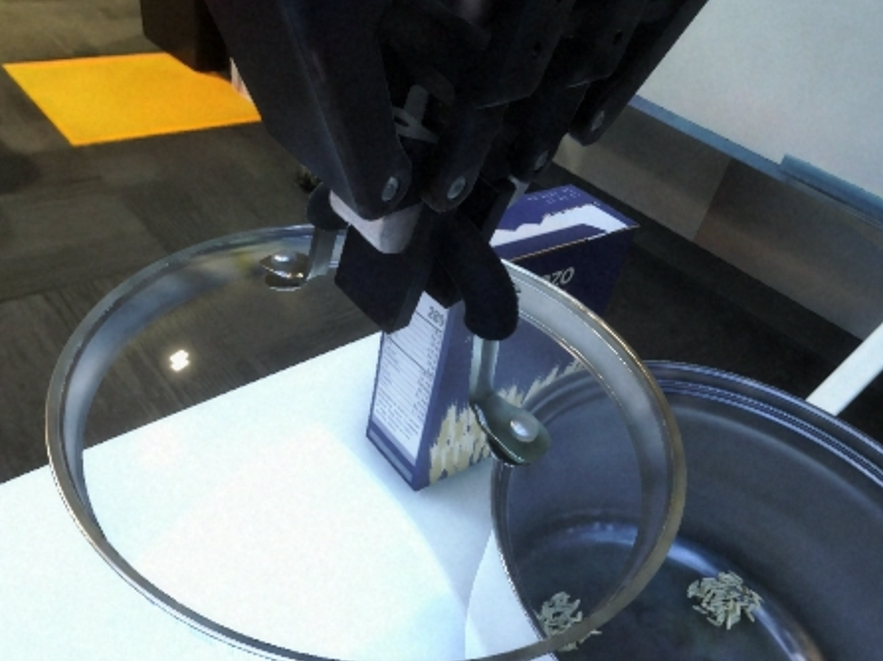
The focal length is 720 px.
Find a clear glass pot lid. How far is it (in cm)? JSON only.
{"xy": [198, 434], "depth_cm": 16.0}
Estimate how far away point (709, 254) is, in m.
1.800
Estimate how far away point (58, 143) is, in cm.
189.0
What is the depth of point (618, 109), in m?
0.166
